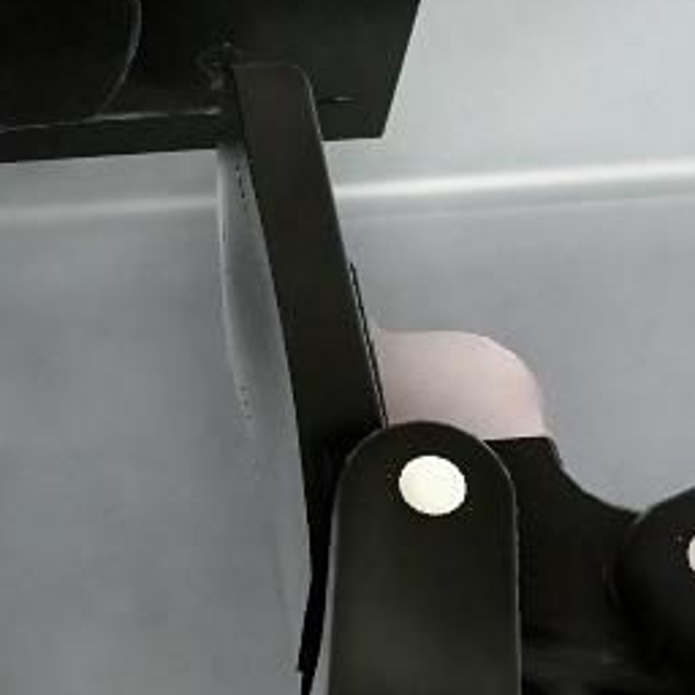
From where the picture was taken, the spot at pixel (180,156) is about 17.8 cm away.
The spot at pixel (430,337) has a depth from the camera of 13.1 cm.
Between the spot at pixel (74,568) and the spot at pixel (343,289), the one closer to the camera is the spot at pixel (343,289).
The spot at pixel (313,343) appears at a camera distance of 12.6 cm.
